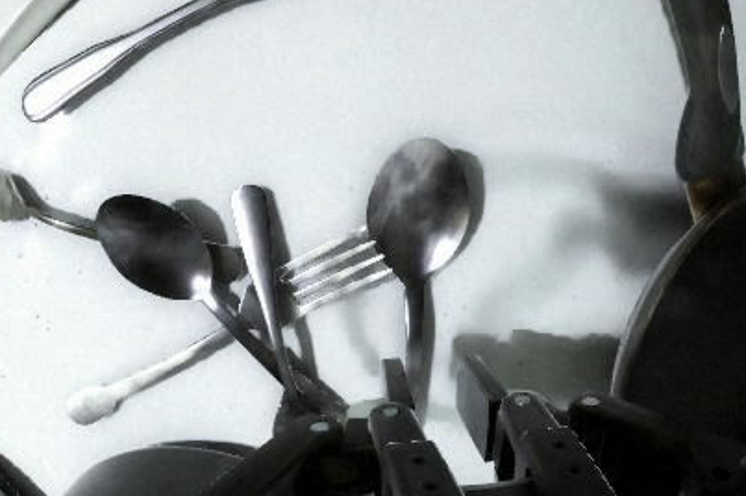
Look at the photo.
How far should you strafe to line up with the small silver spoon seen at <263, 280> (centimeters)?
6.0 left

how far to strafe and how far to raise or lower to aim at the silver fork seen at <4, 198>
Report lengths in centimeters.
18.7 left, 6.6 up

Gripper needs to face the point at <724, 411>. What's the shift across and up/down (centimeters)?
20.2 right, 6.4 down

